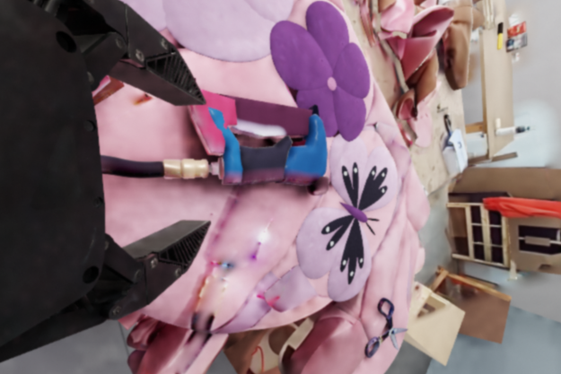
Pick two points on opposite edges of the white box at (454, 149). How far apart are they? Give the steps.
Actual size ≈ 21.8 cm
Endpoints: (452, 133), (459, 177)
Size in pixels = √((459 - 452)² + (177 - 133)²) = 45 px
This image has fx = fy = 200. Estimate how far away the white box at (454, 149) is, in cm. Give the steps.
Depth = focal length · actual size / size in pixels = 200 · 21.8 / 45 = 96.9 cm
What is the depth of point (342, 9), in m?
0.41
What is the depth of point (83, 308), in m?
0.08
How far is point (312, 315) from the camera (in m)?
0.49
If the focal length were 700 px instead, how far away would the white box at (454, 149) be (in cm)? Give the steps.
Depth = focal length · actual size / size in pixels = 700 · 21.8 / 45 = 339.1 cm
